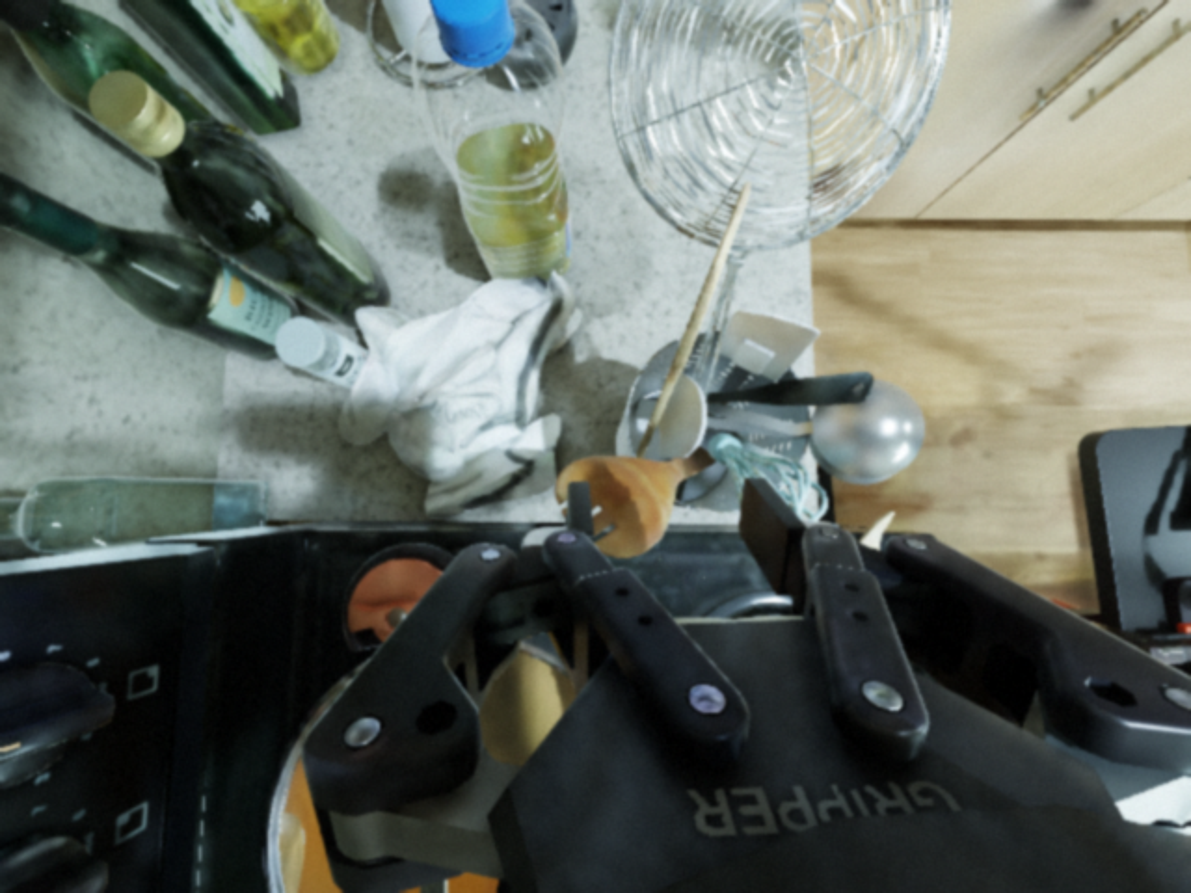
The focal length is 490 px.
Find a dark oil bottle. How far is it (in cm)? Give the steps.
Location: (213, 39)
Opposite edges: (197, 76), (249, 26)
Apparent size = sqrt((249 - 197)^2 + (76 - 26)^2) = 72 px
True size ≈ 6.7 cm
Depth = focal length * true size / apparent size = 490 * 6.7 / 72 = 45.6 cm
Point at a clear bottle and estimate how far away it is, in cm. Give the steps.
Location: (468, 119)
Opposite edges: (437, 153), (563, 135)
Apparent size = sqrt((563 - 437)^2 + (153 - 135)^2) = 127 px
True size ≈ 7.8 cm
Depth = focal length * true size / apparent size = 490 * 7.8 / 127 = 30.1 cm
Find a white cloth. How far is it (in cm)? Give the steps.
Location: (481, 384)
Opposite edges: (447, 311), (487, 504)
Apparent size = sqrt((487 - 447)^2 + (504 - 311)^2) = 197 px
True size ≈ 18.5 cm
Depth = focal length * true size / apparent size = 490 * 18.5 / 197 = 46.0 cm
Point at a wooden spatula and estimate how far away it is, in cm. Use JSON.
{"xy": [698, 307], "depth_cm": 22.1}
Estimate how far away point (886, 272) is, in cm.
140.9
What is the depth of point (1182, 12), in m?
0.73
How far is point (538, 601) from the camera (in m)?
0.12
